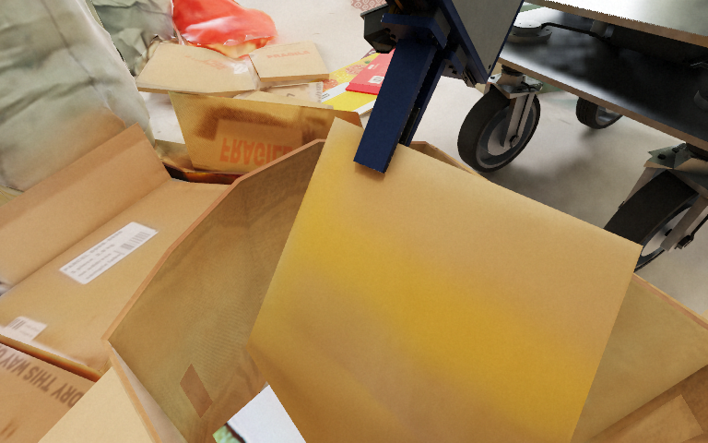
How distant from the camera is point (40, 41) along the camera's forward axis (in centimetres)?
58.8

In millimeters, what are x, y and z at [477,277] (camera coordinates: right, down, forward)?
(72, 33, 204)

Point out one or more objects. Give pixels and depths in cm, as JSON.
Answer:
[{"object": "red plastic bag", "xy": [234, 20], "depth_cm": 144.6}]

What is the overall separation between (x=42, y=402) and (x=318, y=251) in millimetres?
418

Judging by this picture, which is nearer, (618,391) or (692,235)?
(618,391)

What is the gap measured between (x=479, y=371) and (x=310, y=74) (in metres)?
1.096

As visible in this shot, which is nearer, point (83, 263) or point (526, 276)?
point (526, 276)

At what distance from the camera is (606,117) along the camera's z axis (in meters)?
0.861

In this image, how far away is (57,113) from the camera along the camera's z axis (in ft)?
2.100

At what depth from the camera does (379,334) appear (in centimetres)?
23.5

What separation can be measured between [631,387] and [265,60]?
1315mm

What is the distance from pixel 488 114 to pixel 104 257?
2.311 feet

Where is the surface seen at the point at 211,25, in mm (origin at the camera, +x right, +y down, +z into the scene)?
(-571, -786, 1403)

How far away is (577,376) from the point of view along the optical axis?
0.174 meters

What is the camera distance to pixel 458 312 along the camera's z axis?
20.8cm

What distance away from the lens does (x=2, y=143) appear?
1.988 ft

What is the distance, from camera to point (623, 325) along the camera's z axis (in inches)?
9.70

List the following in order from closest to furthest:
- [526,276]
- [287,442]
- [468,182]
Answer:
[526,276], [468,182], [287,442]
